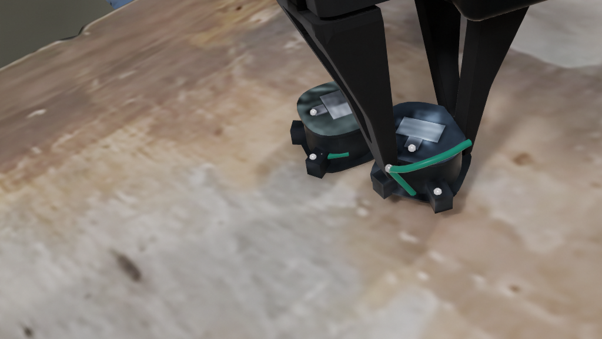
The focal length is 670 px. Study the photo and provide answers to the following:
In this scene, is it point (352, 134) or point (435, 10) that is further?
point (352, 134)

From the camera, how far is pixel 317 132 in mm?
277

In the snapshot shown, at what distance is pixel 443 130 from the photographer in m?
0.253

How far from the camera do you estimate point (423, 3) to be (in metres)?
0.256

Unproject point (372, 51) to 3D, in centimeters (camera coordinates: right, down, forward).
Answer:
(2.2, -3.6, 20.7)

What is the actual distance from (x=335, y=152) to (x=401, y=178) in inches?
1.85

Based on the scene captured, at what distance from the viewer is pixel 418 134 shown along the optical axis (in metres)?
0.253

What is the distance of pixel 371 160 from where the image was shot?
0.291m

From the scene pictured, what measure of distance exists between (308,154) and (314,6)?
104 millimetres

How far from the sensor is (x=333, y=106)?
286mm

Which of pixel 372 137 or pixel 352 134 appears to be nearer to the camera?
pixel 372 137

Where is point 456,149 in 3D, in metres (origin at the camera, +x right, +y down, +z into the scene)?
(0.052, -0.007, 0.228)

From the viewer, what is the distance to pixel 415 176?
25.3cm

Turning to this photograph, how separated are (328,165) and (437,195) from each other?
0.188ft

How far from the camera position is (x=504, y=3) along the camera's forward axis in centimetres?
13.1
